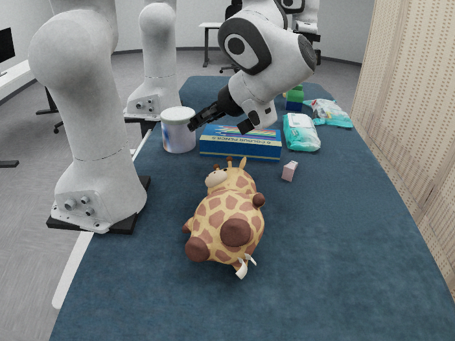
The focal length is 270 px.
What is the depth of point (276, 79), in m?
0.446
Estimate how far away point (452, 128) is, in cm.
100.7
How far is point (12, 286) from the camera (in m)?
1.076
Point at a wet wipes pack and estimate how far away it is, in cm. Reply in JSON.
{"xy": [295, 135], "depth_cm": 74.8}
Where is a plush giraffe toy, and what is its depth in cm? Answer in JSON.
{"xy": [236, 218], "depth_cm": 38.5}
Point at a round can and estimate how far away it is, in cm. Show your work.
Pixel: (173, 135)
Edges: (162, 137), (195, 137)
Span in pixels = 195 - 162 = 33 px
True span ≈ 9.0 cm
Depth = focal length × true span / span in pixels = 270 × 9.0 / 33 = 73.6 cm
